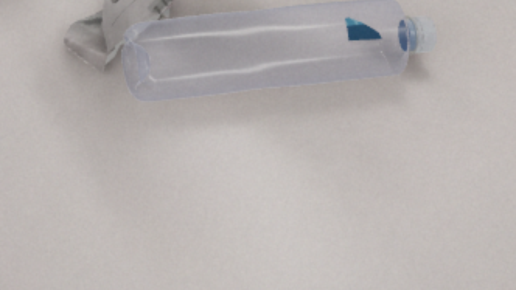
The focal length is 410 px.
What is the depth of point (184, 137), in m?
0.311
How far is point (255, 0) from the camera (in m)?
0.405
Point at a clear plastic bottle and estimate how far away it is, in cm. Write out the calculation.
Pixel: (278, 47)
Edges: (274, 7), (283, 86)
Span in pixels = √((283 - 274)² + (86 - 7)²) = 80 px
Actual span ≈ 5.9 cm
Depth = focal length × actual span / span in pixels = 410 × 5.9 / 80 = 30.2 cm
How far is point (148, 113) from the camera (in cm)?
32.7
